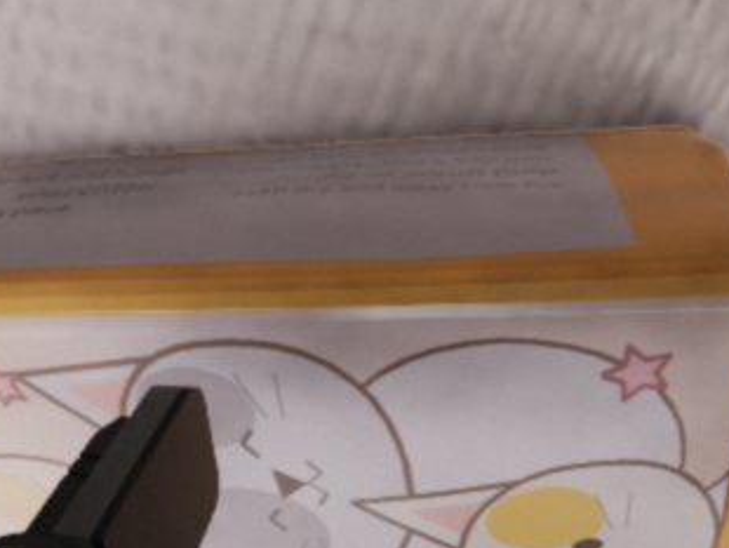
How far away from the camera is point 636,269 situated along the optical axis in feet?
0.405

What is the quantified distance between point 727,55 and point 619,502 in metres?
0.113

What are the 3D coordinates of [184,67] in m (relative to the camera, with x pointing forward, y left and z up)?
(0.181, 0.046, 0.052)

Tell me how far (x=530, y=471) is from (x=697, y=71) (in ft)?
0.353

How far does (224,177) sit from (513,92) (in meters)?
0.073

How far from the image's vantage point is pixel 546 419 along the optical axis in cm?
13.8

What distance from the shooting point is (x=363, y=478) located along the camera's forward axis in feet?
0.490

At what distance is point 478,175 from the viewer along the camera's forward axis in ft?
0.510

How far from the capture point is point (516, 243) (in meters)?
0.132

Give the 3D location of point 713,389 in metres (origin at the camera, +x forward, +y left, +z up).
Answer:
(0.132, -0.067, -0.023)

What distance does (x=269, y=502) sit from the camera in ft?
0.510

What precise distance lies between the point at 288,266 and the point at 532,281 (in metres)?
0.043

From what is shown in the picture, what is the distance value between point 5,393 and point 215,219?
59 millimetres

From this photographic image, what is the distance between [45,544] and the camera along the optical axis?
2.83 inches

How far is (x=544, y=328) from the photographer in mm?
126

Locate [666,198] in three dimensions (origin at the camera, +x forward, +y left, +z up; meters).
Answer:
(0.140, -0.060, 0.015)

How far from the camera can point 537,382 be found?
0.437ft
